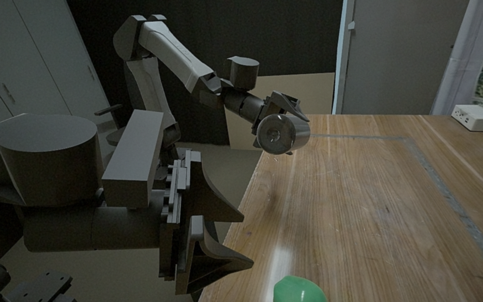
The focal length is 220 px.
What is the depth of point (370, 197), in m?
0.53
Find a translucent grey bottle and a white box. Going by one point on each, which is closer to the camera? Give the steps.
Translucent grey bottle: pixel (284, 134), depth ~ 32.0 cm
White box: pixel (467, 120), depth ~ 75.0 cm
Comparison: 32.0 < 75.0
Closer to the camera: translucent grey bottle
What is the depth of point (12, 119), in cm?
16.3
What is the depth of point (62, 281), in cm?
41.7
